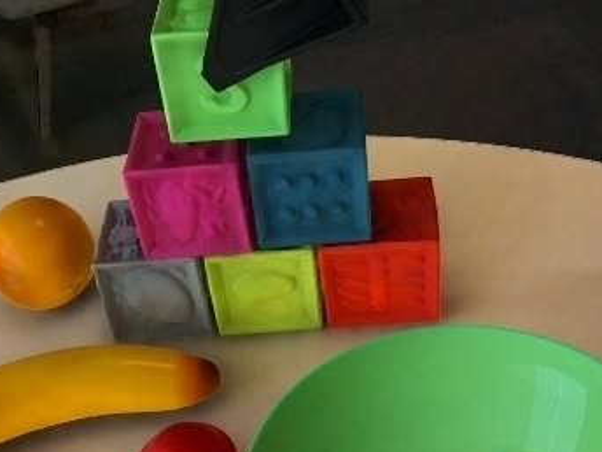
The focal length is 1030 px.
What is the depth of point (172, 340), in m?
0.542
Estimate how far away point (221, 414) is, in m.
0.498
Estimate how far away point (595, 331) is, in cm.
50.7
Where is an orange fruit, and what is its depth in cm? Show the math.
Location: (32, 246)
Edge pixels: (39, 196), (39, 310)
Apparent size = 310 - 196 = 114 px
Actual size ~ 6.2 cm
Depth = focal length * actual size / apparent size = 1030 * 6.2 / 114 = 56.0 cm
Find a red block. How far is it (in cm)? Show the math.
Location: (368, 268)
Edge pixels: (374, 180), (383, 323)
Apparent size = sqrt((383 - 374)**2 + (323 - 180)**2) = 143 px
Actual size ~ 7.5 cm
Depth = focal length * actual size / apparent size = 1030 * 7.5 / 143 = 54.0 cm
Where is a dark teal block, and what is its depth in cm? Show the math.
Location: (314, 197)
Edge pixels: (302, 92), (313, 244)
Apparent size = sqrt((313 - 302)**2 + (244 - 92)**2) = 152 px
Actual size ~ 7.5 cm
Depth = focal length * actual size / apparent size = 1030 * 7.5 / 152 = 50.8 cm
